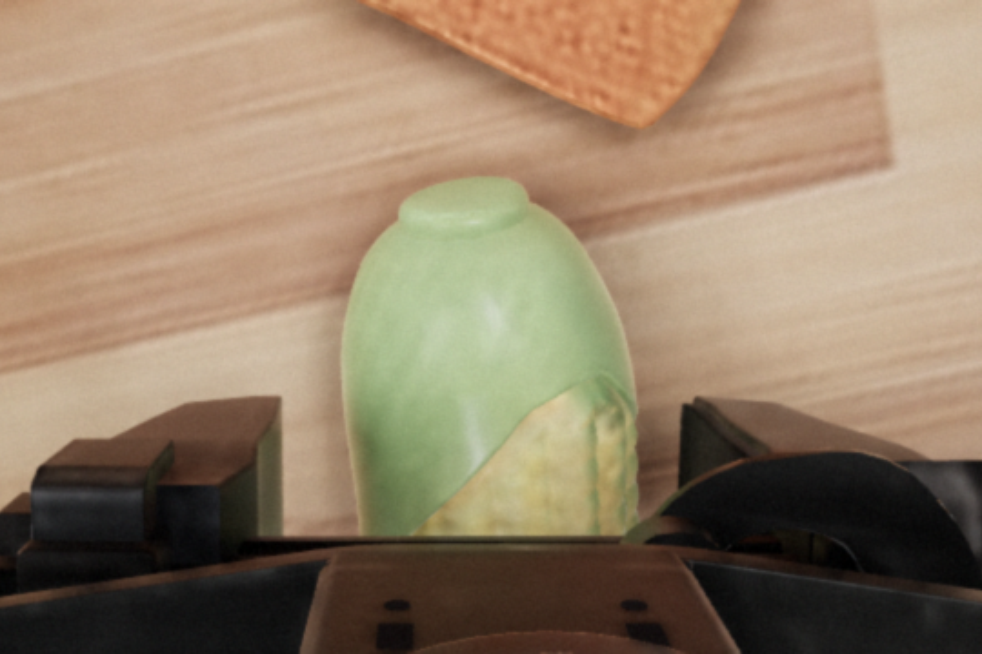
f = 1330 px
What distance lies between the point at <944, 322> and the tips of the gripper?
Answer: 7.0 centimetres
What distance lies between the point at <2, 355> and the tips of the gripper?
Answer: 6.9 centimetres
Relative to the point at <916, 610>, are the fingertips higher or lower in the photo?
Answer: higher
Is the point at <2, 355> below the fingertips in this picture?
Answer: no
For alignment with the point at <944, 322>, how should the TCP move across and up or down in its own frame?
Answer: right 6.5 centimetres, up 1.6 centimetres
